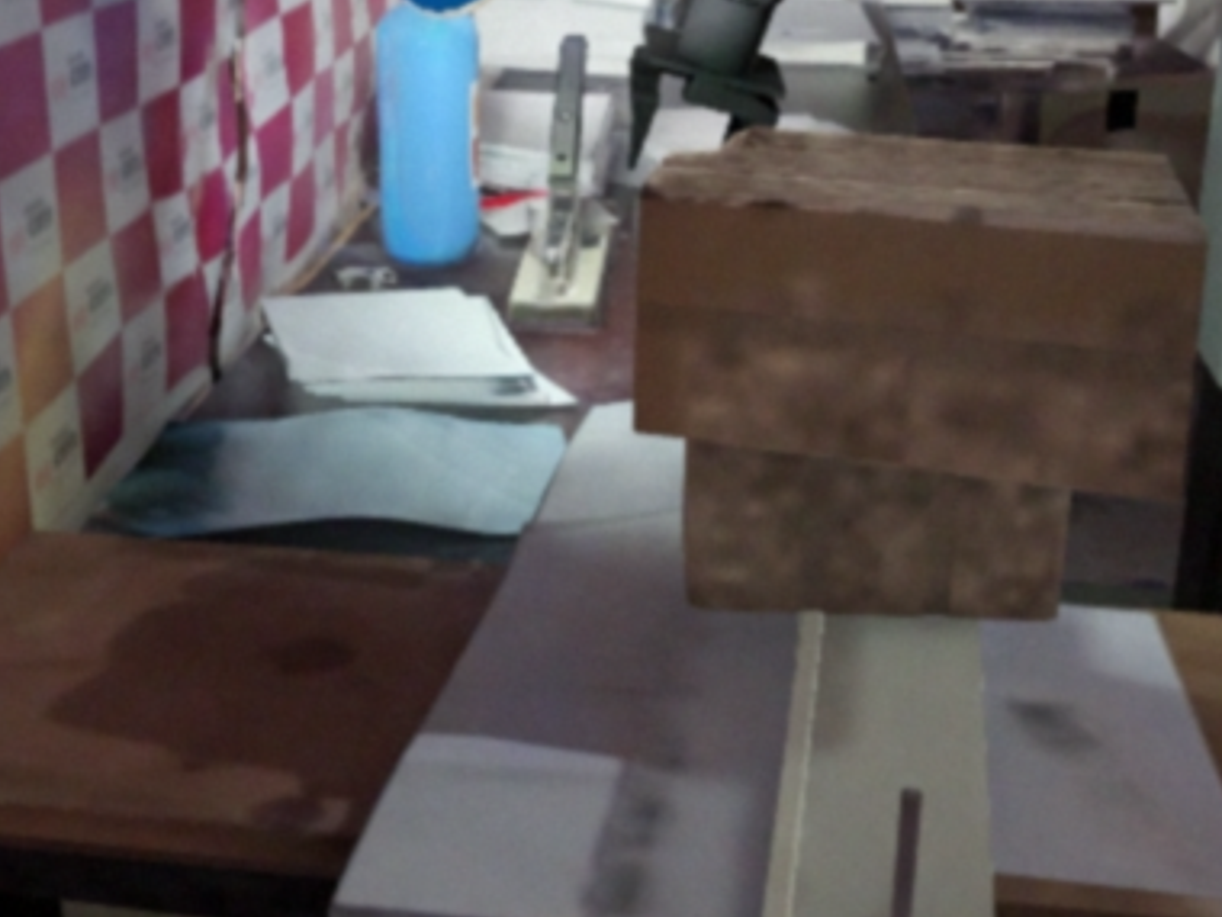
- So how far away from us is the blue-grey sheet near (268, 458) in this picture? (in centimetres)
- It's about 97.4 cm away.
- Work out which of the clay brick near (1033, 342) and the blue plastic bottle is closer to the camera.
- the clay brick
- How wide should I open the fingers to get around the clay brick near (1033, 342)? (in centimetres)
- 18.4 cm or so.
